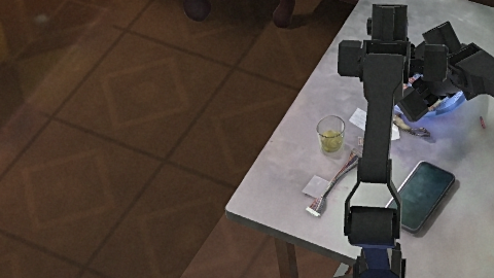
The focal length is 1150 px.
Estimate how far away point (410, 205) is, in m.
2.17
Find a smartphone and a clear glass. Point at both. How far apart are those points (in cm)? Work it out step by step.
Smartphone: pixel (428, 176), depth ~ 221.2 cm
Clear glass: pixel (330, 128), depth ~ 227.9 cm
Offset across the image ~ 20.9 cm
Depth offset = 227.9 - 221.2 = 6.7 cm
Total distance = sqrt(offset across the image**2 + depth offset**2) = sqrt(20.9**2 + 6.7**2) = 21.9 cm
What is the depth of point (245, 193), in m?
2.23
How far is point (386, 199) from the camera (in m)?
2.20
